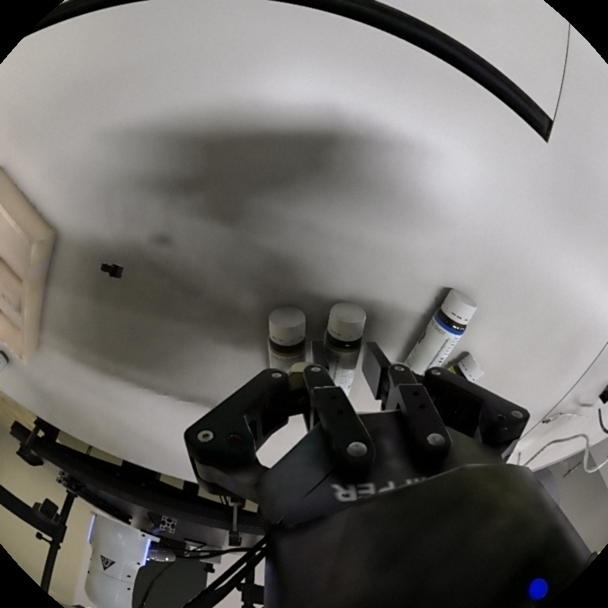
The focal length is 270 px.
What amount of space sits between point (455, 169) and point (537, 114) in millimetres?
86

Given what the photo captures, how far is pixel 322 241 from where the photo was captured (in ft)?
0.473

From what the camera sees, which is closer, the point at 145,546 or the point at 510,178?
the point at 510,178

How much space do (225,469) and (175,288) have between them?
12.3 cm

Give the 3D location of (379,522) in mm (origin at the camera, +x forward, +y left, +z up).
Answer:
(31, -12, -35)

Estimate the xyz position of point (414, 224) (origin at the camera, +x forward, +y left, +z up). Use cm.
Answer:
(13.8, -6.3, 4.5)

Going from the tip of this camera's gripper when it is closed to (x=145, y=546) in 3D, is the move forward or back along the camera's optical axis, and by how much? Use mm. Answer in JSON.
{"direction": "forward", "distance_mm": 168}

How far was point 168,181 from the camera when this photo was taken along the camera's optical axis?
0.402 feet

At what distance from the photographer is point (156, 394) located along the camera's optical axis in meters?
0.219

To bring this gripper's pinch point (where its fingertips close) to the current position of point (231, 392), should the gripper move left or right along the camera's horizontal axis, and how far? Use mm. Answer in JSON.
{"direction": "left", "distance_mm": 87}

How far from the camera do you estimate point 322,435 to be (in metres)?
0.082

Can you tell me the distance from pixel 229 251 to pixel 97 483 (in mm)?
560

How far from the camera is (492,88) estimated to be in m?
0.090

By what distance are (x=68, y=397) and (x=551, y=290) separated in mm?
550

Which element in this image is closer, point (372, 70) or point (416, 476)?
point (416, 476)

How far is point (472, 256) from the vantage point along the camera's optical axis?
148 mm

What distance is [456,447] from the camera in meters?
0.070

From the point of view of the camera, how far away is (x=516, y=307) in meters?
0.170

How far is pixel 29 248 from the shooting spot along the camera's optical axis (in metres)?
0.107

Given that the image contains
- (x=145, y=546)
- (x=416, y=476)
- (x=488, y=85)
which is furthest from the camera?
(x=145, y=546)

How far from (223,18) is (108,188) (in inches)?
4.60

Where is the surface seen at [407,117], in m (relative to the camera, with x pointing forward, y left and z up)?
(0.106, -0.053, 0.095)

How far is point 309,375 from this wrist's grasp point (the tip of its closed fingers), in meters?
0.059

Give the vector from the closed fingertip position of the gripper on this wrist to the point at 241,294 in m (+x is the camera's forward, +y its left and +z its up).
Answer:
(-0.009, 0.064, 0.039)

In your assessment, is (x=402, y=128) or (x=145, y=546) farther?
(x=145, y=546)

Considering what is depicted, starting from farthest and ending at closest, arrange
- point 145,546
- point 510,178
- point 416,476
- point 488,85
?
1. point 145,546
2. point 510,178
3. point 488,85
4. point 416,476

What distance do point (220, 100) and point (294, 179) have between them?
0.191ft
